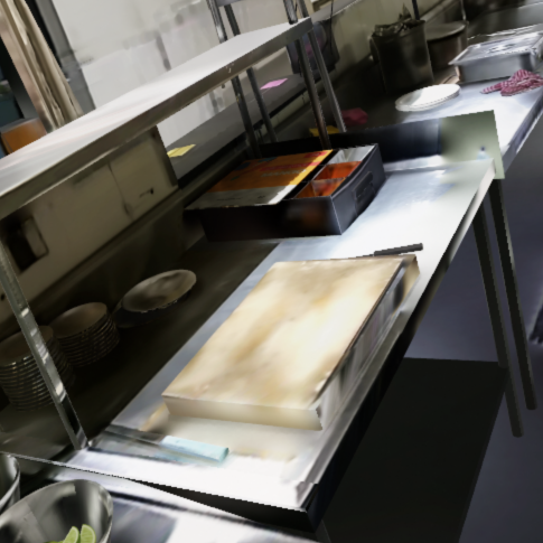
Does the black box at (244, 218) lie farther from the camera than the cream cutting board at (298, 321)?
yes
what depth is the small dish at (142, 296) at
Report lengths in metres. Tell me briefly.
Maybe 1.63 metres.
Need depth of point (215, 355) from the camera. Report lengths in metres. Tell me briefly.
Somewhere near 1.22 metres.
